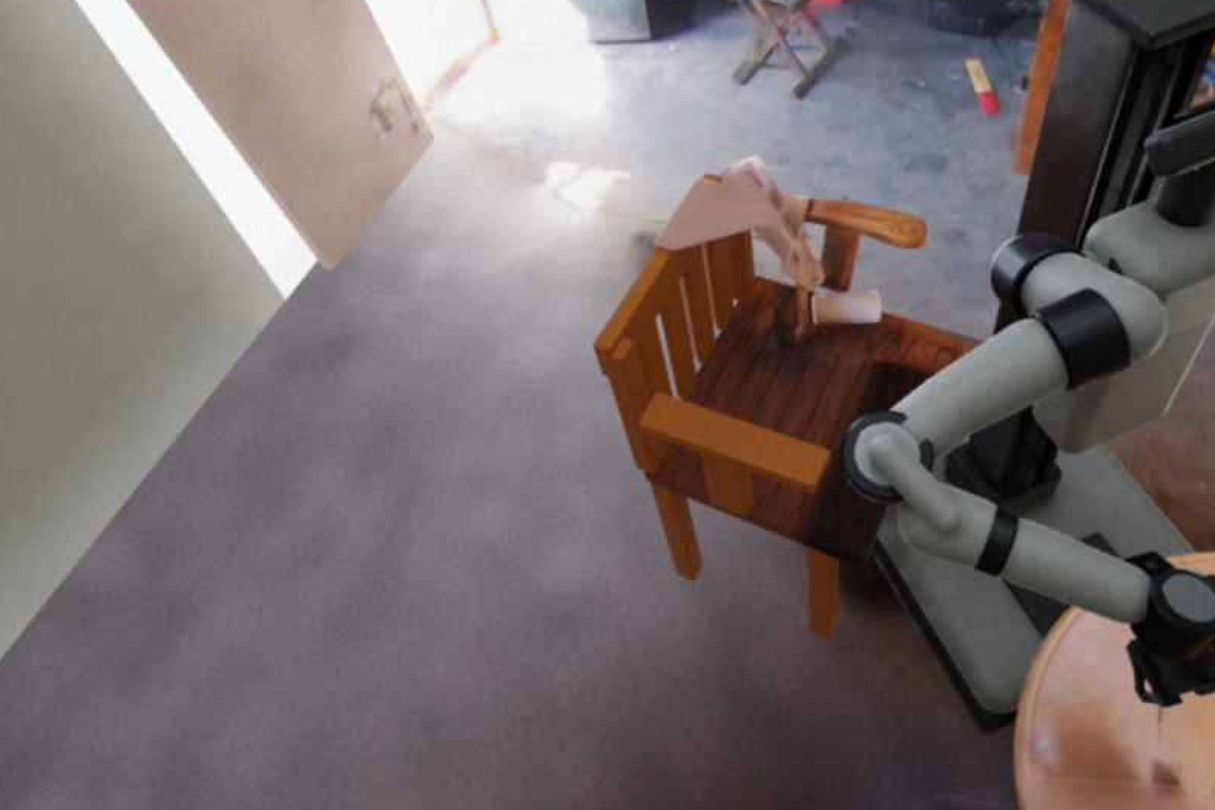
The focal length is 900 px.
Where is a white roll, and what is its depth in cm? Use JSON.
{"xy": [829, 307], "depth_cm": 166.7}
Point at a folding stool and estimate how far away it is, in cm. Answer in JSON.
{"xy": [796, 5], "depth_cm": 260.6}
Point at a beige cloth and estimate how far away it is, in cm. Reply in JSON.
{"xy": [798, 206], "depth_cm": 157.5}
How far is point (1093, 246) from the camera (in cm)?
98.4
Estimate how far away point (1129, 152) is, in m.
1.010
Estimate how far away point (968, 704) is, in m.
1.548
